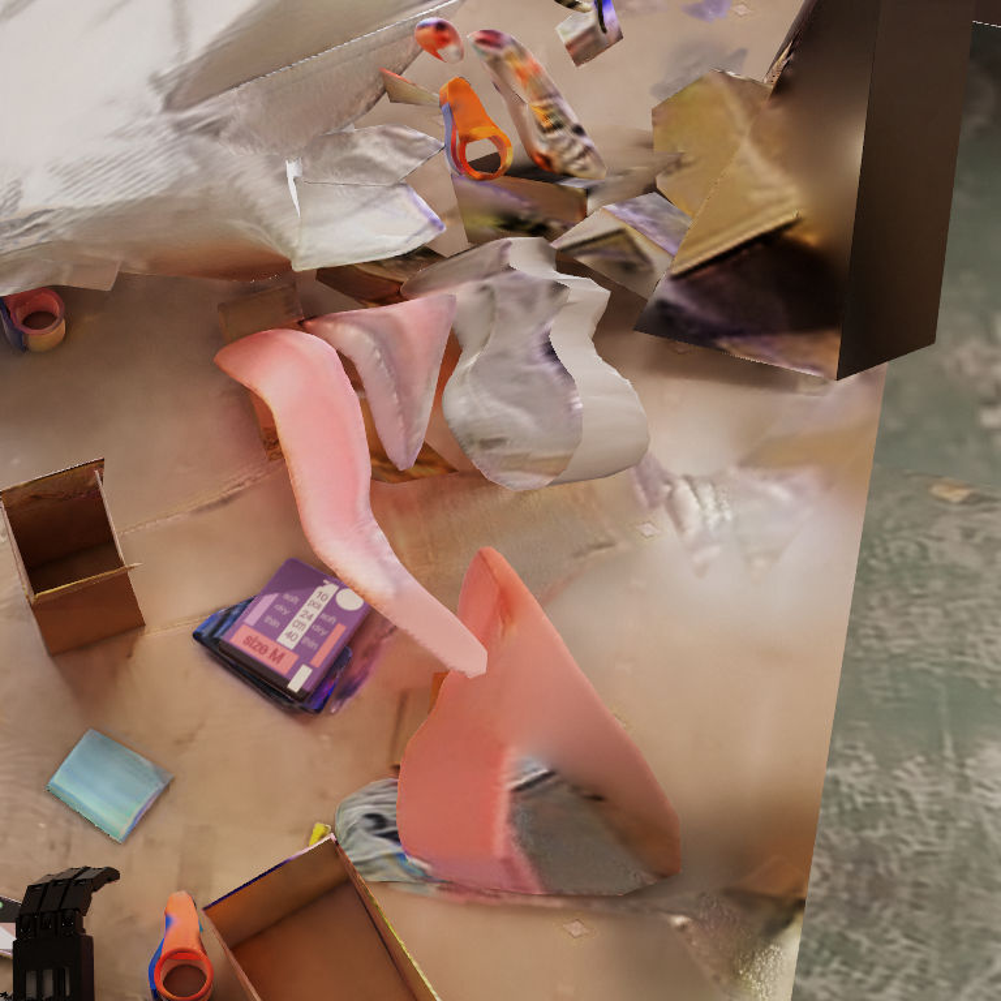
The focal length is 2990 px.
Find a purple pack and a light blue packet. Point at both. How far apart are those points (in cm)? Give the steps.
Purple pack: pixel (293, 658), depth ≈ 447.0 cm
Light blue packet: pixel (123, 791), depth ≈ 439.1 cm
Gap in the image plane ≈ 31.1 cm
Depth gap = 447.0 - 439.1 = 7.9 cm
Total distance = sqrt(gap in the image plane^2 + depth gap^2) = sqrt(31.1^2 + 7.9^2) = 32.1 cm
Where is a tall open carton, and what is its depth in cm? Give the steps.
Position in the image: (67, 562)
Edges: (19, 575), (118, 541)
Apparent size = sqrt((118 - 19)^2 + (575 - 541)^2) = 105 px
Physical size ≈ 14.9 cm
Depth = focal length * physical size / apparent size = 2990 * 14.9 / 105 = 424.3 cm
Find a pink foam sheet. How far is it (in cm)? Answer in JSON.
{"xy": [578, 791], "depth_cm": 436.1}
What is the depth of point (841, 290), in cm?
470.3
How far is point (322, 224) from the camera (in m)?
4.581
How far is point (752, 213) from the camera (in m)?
4.680
